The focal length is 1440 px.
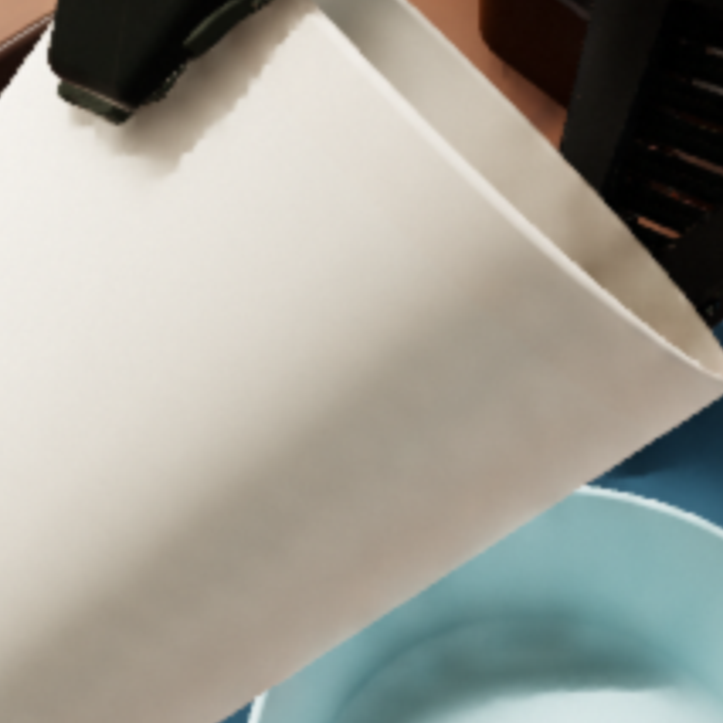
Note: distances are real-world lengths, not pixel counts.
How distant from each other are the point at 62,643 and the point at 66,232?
39 mm

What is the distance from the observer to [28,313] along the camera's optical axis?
12.5 centimetres

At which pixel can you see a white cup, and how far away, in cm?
(215, 300), 11.8 cm

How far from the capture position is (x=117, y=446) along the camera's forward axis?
12.4 centimetres

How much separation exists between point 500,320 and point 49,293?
0.039 m

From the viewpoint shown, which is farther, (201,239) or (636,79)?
(636,79)

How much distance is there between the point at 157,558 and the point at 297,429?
0.061ft

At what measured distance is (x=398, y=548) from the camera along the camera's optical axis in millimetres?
133

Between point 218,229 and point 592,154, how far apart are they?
8.1 centimetres

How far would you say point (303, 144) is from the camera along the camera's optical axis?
0.368 feet

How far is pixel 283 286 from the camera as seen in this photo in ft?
0.380

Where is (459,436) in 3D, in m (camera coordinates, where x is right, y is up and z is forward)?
(0.008, -0.006, 0.123)

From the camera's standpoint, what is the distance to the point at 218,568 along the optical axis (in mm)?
129

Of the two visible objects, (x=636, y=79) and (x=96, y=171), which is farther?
(x=636, y=79)

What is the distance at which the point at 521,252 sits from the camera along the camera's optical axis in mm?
113

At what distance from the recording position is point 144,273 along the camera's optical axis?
119 millimetres

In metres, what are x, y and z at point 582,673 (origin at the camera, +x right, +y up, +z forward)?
(0.045, -0.063, 0.313)
